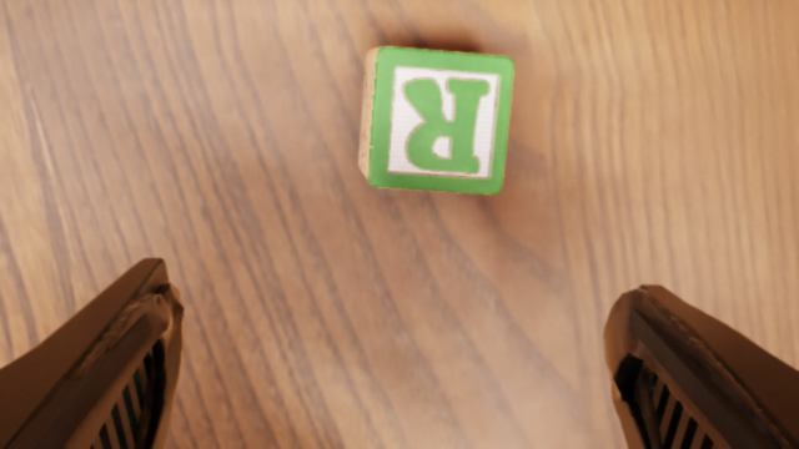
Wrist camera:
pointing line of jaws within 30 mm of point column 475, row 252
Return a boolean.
false

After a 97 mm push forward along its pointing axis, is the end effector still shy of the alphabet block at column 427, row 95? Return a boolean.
false

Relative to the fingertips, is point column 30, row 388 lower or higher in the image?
lower

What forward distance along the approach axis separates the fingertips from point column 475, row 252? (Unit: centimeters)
7.5 cm

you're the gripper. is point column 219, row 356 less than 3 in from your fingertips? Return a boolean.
false

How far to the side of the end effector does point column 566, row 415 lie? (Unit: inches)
1.8 in to the right

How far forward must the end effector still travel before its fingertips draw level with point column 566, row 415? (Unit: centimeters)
5.7 cm

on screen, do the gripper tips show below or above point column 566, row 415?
above

